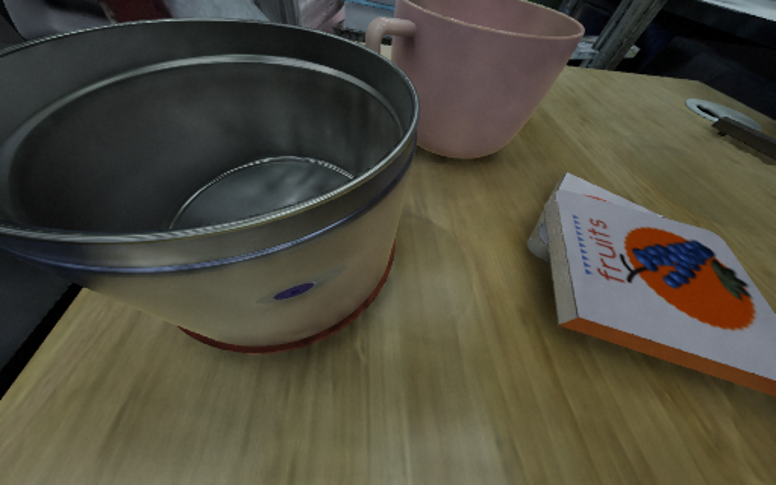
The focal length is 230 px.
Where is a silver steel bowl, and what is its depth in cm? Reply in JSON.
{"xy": [276, 153], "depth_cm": 13.8}
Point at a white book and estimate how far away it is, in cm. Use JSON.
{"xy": [705, 300], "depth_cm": 11.3}
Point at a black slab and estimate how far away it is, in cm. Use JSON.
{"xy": [750, 137], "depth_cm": 27.4}
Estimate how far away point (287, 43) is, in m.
0.101
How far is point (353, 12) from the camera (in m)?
0.429
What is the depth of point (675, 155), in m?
0.254
